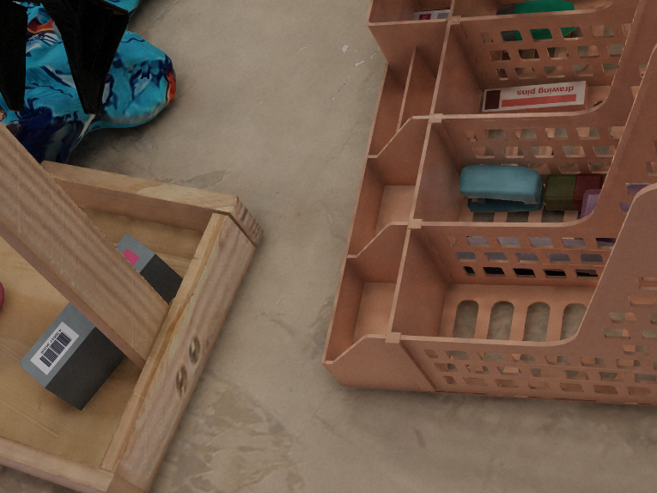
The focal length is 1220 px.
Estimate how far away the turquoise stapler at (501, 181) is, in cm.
89.0
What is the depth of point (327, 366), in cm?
83.1
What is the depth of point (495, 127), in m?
0.814
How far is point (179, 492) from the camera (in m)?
0.875
